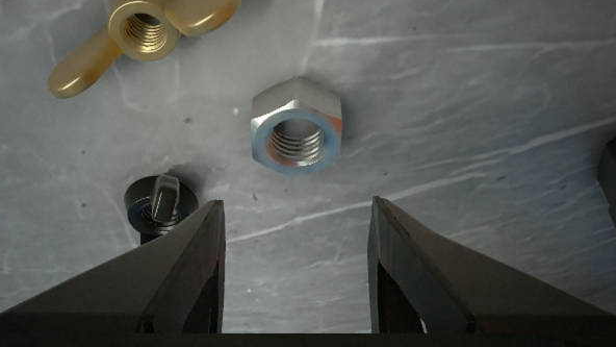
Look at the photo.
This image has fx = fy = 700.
Q: Would the hand remain short of the black nut near (615, 151) following a 7 centimeters forward move along its axis? Yes or no?
A: No.
Q: What two moves in the plane perpendicular to the gripper's axis would put the TCP in line with the black nut near (615, 151)? Tell me briefly.
A: 8.7 centimeters to the right and 0.1 centimeters up.
Q: Does the TCP fall short of the point at (16, 147) after 1.9 centimeters along its heading? Yes or no?
A: Yes.
Q: fingertips—the point at (124, 197) distance? Tell me briefly.
A: My estimate: 6.9 centimeters.
Q: Quick one: is the point at (16, 147) leftward of the tool tip? Yes or no?
A: Yes.
